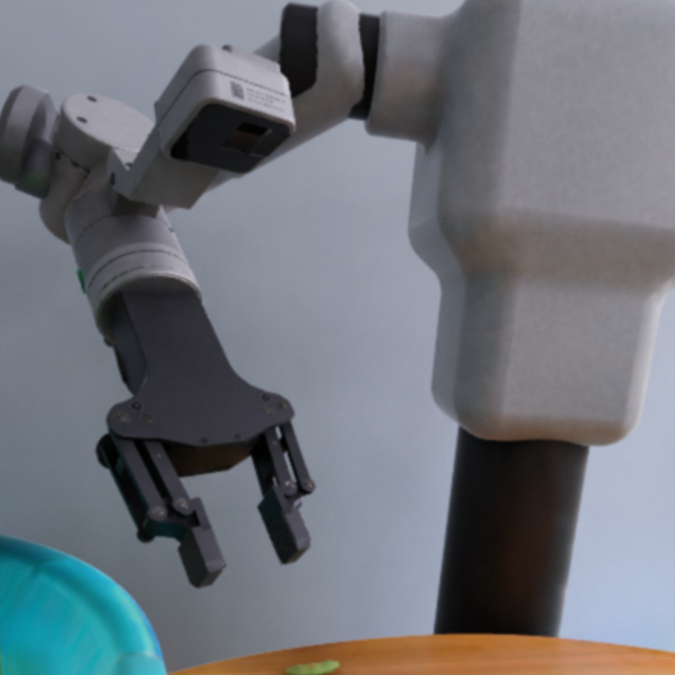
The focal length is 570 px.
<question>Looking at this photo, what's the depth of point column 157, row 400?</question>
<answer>About 9.7 inches.</answer>
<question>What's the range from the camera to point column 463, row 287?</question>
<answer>Roughly 20.7 inches from the viewpoint.</answer>
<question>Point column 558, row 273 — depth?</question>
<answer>Around 19.1 inches.</answer>
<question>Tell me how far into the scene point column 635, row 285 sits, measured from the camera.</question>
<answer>Close to 19.4 inches.</answer>
